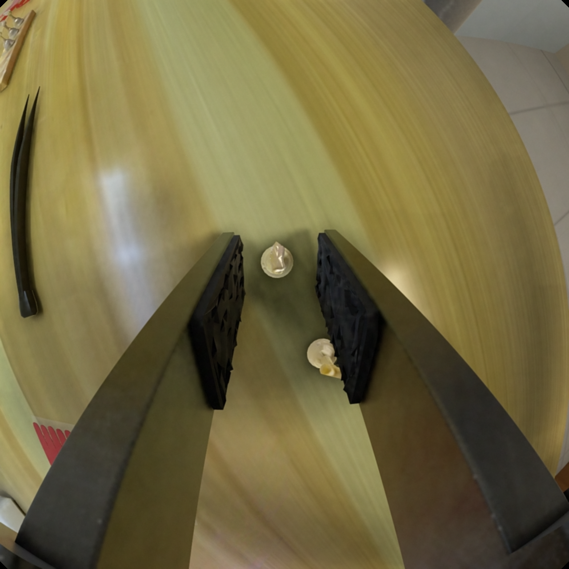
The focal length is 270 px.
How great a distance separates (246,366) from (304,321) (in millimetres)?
29

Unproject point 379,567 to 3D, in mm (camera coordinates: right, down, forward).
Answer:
(73, 217, 118)

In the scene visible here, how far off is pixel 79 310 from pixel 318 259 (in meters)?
0.109

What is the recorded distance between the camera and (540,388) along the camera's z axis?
114 millimetres

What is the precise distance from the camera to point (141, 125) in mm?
99

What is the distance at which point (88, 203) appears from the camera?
100mm

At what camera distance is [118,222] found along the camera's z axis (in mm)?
101

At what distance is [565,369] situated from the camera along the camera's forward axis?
0.115m

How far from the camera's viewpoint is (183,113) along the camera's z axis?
9.9cm

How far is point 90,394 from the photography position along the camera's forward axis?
104 mm

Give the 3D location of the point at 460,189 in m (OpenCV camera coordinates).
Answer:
(0.083, -0.045, 0.105)

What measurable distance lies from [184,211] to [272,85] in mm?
69

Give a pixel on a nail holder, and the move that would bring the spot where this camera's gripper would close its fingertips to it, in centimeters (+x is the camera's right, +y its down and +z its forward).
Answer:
(271, 263), offset (-0.2, 0.0, -1.1)

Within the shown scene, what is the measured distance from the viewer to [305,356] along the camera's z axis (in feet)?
0.350

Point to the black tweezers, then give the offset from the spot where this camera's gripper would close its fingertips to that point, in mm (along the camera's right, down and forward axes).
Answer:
(21, 263), offset (-132, -4, 1)

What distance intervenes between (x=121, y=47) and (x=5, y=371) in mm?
209

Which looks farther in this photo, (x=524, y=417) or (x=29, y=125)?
(x=524, y=417)
